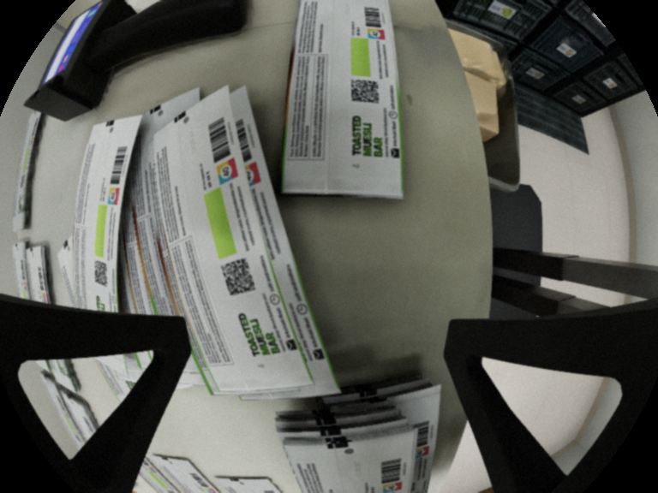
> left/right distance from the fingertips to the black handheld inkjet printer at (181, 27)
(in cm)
12.3 left
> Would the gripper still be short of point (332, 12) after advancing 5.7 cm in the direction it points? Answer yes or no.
Yes
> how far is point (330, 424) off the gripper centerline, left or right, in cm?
0.6 right
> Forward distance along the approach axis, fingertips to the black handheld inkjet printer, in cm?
7.5
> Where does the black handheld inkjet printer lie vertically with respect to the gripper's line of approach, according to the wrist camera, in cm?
21.2 up
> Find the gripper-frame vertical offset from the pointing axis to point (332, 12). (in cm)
22.3 up
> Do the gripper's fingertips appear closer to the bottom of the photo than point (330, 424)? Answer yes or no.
No
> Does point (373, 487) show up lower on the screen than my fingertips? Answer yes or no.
Yes
